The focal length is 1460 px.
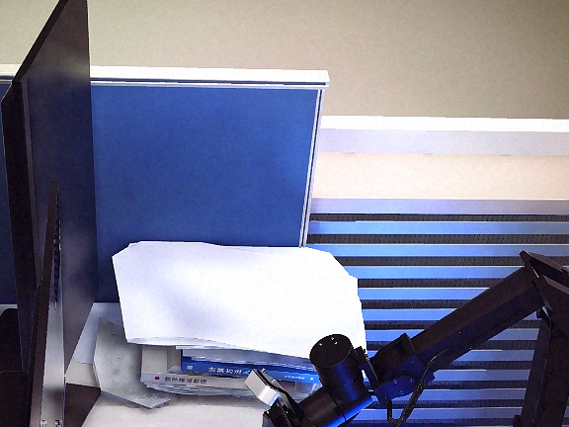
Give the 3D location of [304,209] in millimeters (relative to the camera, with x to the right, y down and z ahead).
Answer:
(34, -8, 2481)

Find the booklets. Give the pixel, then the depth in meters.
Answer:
[186, 388], 2.348 meters

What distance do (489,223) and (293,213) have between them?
1.188 feet

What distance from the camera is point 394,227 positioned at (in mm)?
2571

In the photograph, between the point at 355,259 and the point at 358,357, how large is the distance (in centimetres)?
63.8

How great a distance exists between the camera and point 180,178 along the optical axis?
241.8cm

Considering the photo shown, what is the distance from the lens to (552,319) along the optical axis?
1.978m

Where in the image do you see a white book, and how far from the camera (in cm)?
[152,370], 233.3 cm

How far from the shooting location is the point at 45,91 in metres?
2.004

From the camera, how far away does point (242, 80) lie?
232.6 centimetres

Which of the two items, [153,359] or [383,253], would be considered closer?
[153,359]

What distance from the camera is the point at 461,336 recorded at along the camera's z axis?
199.6 centimetres

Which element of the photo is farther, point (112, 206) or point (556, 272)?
point (112, 206)

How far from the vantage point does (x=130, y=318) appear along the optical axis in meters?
2.311

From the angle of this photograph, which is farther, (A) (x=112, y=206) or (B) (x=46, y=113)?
(A) (x=112, y=206)

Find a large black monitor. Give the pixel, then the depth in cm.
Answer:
[19,400], 178.7 cm

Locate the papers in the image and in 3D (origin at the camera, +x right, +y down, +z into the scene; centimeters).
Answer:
[268,292], at (-2.7, 12.9, 241.2)

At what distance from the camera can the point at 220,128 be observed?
2372 millimetres

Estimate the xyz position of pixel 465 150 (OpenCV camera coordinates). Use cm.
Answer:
(33.0, -11.4, 267.4)

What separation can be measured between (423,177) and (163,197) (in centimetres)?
47.8

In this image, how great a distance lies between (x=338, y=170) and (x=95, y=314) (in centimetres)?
49.6
